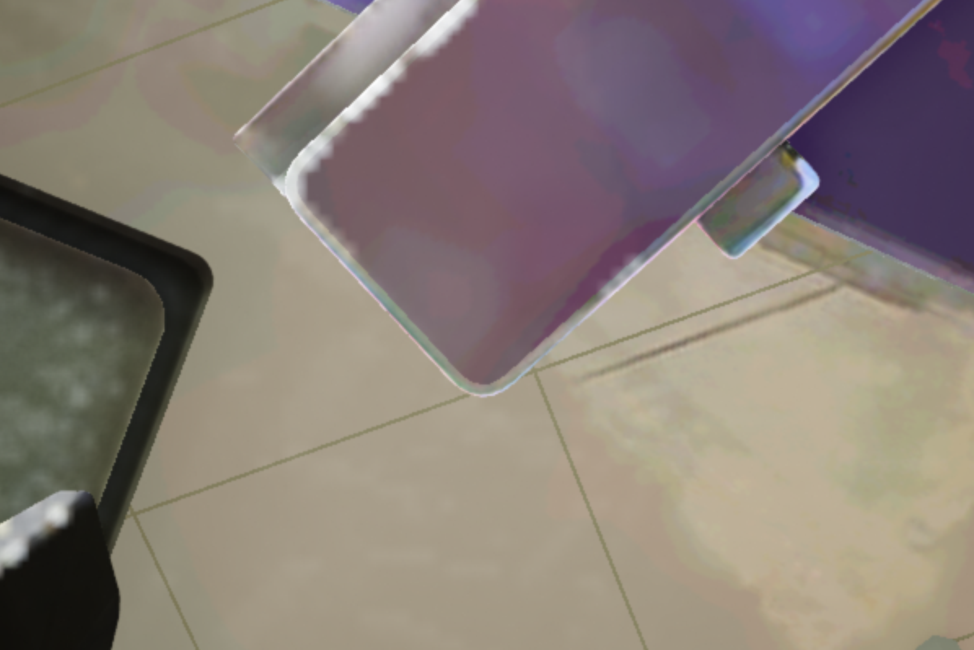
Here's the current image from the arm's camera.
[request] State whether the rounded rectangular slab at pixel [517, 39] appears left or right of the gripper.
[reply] Left, that's it.
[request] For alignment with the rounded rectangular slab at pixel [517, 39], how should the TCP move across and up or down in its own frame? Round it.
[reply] Move 0.02 m to the left and 0.02 m down.
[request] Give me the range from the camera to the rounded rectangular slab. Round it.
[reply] The depth is 0.29 m.
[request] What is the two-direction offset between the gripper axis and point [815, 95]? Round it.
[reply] In the gripper frame, pointing the fingers straight at point [815, 95] calls for a shift of 0.05 m to the right and 0.03 m down.
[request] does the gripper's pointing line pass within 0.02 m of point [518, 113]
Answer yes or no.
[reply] No
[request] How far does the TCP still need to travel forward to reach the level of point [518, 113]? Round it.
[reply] Point [518, 113] is 0.18 m ahead.
